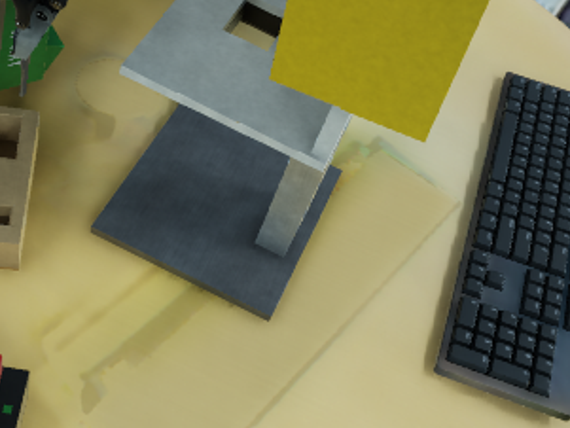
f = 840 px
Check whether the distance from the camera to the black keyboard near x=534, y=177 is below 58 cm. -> no
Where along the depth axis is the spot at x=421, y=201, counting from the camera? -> 88.0 cm
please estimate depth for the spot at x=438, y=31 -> 47.3 cm
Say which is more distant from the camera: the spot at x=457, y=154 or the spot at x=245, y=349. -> the spot at x=457, y=154
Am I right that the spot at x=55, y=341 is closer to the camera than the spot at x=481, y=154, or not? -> yes
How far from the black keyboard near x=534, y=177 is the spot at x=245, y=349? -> 39.2 cm
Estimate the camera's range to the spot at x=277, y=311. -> 74.9 cm
